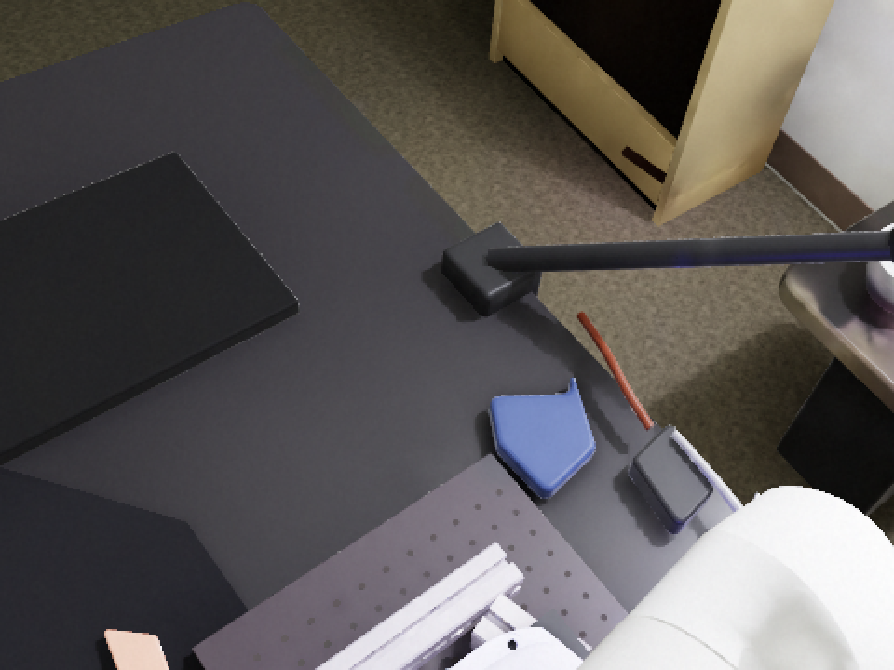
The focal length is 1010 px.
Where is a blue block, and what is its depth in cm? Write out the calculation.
Position in the image: (529, 423)
Opposite edges: (497, 453), (590, 430)
Size in pixels = √((590 − 497)² + (453 − 430)²) = 96 px
Real size ≈ 9.3 cm
Distance = focal length × real size ÷ size in pixels = 1010 × 9.3 ÷ 96 = 97.8 cm
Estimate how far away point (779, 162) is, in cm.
230.3
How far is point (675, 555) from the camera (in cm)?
94.6
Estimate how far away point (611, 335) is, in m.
1.994
